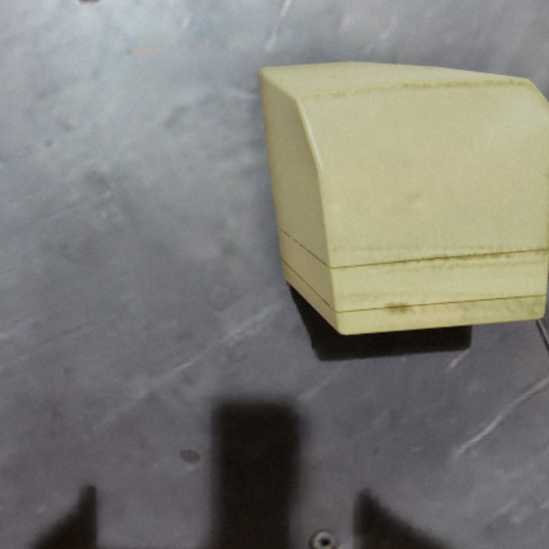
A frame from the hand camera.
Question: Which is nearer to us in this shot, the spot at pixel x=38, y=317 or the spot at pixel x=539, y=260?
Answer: the spot at pixel x=539, y=260

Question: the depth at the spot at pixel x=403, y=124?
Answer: 154 mm

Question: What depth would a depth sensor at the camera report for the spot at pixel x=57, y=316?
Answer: 216 mm

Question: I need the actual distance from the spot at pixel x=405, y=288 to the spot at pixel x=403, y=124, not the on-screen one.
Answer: 38 mm

